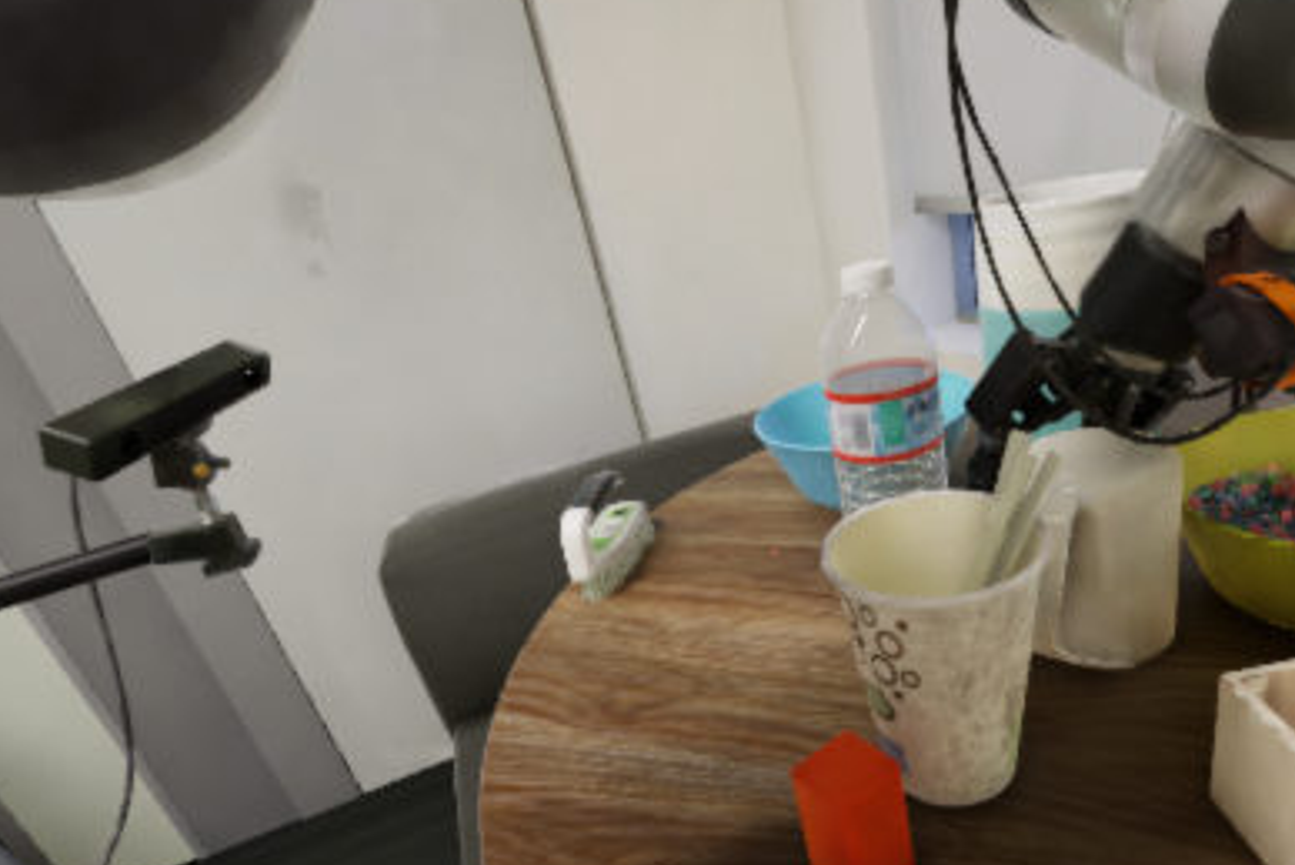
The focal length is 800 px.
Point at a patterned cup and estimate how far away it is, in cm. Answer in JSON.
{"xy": [939, 703], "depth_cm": 30.6}
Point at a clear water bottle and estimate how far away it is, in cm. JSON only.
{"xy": [869, 419], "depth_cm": 42.1}
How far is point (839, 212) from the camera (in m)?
1.875
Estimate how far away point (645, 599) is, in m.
0.551
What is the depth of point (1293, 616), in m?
0.383
